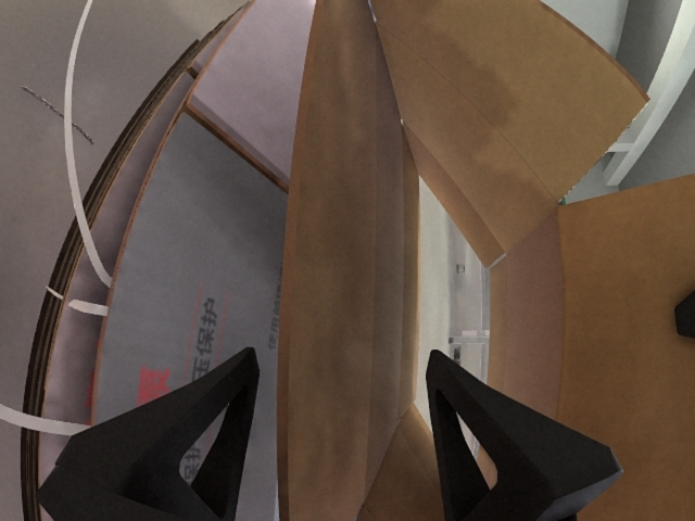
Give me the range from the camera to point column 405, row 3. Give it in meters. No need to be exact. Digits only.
0.16

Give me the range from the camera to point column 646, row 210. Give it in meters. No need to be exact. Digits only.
0.11

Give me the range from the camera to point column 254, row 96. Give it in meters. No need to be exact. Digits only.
0.16

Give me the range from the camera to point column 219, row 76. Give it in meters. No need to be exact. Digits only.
0.14

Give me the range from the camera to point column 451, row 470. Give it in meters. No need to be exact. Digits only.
0.08

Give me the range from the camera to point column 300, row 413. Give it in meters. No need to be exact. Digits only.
0.09

